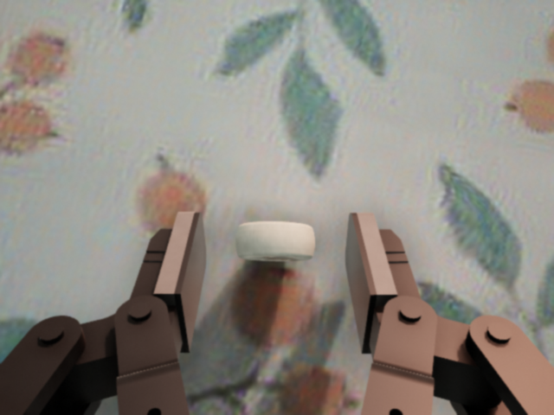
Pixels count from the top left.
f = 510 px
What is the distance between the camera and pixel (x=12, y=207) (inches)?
6.8 in
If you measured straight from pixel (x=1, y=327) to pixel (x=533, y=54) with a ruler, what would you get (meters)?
0.203 m
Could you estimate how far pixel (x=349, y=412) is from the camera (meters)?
0.161 m
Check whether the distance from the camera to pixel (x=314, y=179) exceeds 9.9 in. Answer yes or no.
no
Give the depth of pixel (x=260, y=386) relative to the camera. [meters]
0.162 m
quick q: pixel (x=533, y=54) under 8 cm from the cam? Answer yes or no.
no
